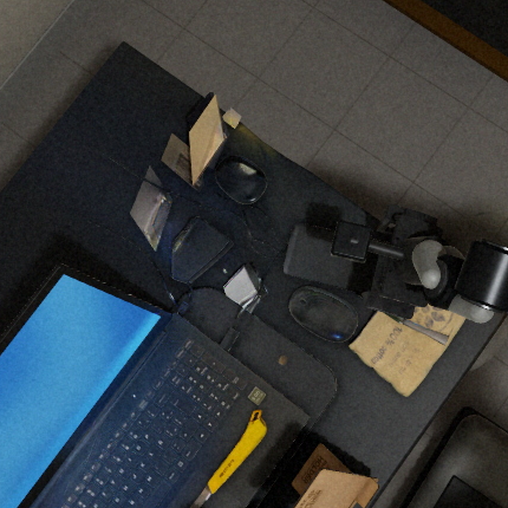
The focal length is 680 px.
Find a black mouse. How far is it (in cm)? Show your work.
Location: (235, 182)
Edges: (219, 162), (260, 195)
Span in the image = √((260 − 219)² + (195 − 162)²) = 53 px
Actual span ≈ 7.6 cm
Distance = focal length × actual span / span in the image = 680 × 7.6 / 53 = 97.5 cm
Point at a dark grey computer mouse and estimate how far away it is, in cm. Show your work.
Location: (330, 323)
Edges: (290, 297), (355, 330)
Span in the image = √((355 − 290)² + (330 − 297)²) = 73 px
Actual span ≈ 10.1 cm
Distance = focal length × actual span / span in the image = 680 × 10.1 / 73 = 94.1 cm
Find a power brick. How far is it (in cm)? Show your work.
Location: (213, 246)
Edges: (177, 280), (216, 229)
Span in the image = √((216 − 177)² + (280 − 229)²) = 64 px
Actual span ≈ 9.0 cm
Distance = focal length × actual span / span in the image = 680 × 9.0 / 64 = 95.6 cm
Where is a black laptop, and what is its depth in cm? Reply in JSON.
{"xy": [110, 486], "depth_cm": 90.1}
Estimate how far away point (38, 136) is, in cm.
183.0
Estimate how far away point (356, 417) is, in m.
0.937
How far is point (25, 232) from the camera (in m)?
0.992
